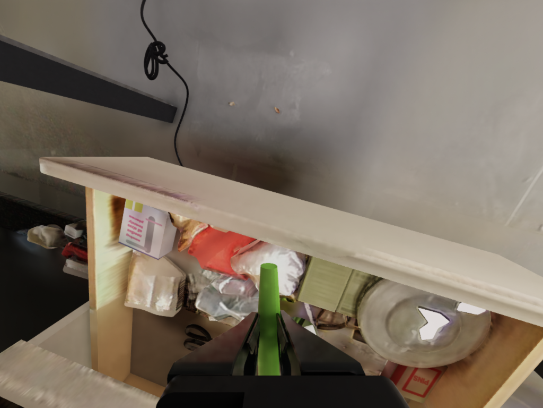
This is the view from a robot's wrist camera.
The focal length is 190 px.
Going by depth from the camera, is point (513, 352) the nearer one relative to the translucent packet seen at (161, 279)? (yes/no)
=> yes
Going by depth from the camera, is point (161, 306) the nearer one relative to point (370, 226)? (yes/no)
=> no
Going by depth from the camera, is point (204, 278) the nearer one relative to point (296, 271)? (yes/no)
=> no
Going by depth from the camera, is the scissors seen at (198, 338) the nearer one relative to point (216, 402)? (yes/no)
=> no
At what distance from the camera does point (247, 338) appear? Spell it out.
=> nine centimetres
